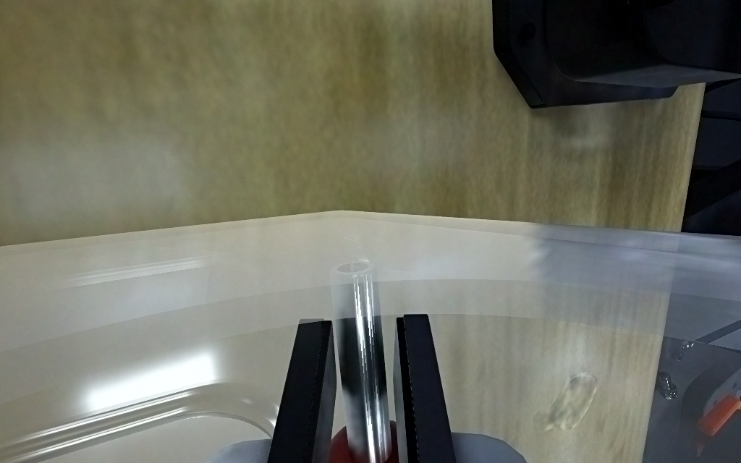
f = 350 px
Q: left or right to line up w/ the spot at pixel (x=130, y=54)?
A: The side of the gripper that the spot at pixel (x=130, y=54) is on is the left.
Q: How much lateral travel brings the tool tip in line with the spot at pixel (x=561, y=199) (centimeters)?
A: Measured left/right from the fingertips, the spot at pixel (x=561, y=199) sits 6.9 cm to the right.
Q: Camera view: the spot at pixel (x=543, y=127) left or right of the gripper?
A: The spot at pixel (x=543, y=127) is positioned to the gripper's right.
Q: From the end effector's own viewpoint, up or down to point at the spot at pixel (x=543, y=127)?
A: To be aimed dead at the spot at pixel (x=543, y=127), I should move in my camera view up.
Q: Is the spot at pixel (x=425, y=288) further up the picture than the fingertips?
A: Yes.
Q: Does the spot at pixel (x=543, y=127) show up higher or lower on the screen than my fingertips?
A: In the image, the spot at pixel (x=543, y=127) appears higher than the fingertips.
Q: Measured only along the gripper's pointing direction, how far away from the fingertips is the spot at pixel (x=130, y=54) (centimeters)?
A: Projected onto the approach axis, the distance from the fingertips to the spot at pixel (x=130, y=54) comes to 1.3 cm.
